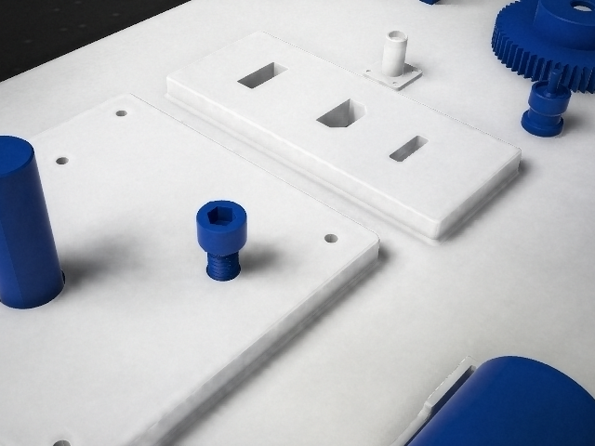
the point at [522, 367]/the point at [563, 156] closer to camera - the point at [522, 367]
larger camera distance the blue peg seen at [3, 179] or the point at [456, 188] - the point at [456, 188]
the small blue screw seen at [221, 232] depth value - 7.5 inches
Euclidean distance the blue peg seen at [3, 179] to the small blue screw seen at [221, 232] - 2.0 inches
